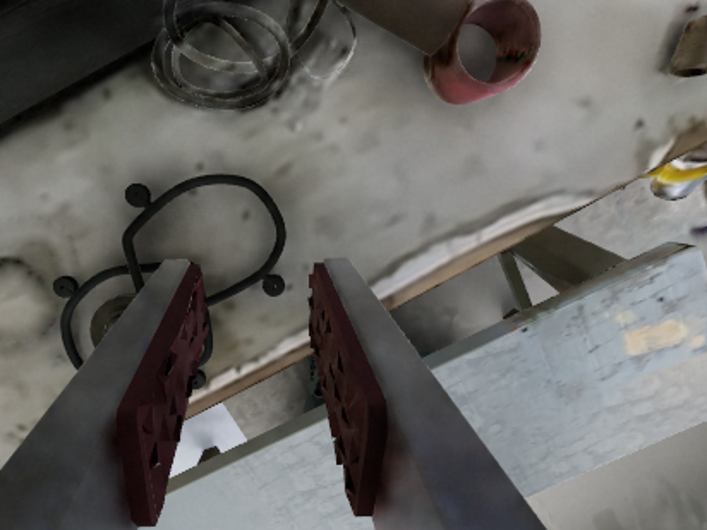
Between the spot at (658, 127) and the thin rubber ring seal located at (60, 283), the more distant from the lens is the spot at (658, 127).
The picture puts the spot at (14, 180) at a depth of 7 centimetres.
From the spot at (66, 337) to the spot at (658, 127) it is 16 centimetres.
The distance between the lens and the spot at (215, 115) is 8 centimetres.
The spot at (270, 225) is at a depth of 9 centimetres.
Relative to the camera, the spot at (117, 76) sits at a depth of 7 centimetres.
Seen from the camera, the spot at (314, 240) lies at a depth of 10 centimetres.
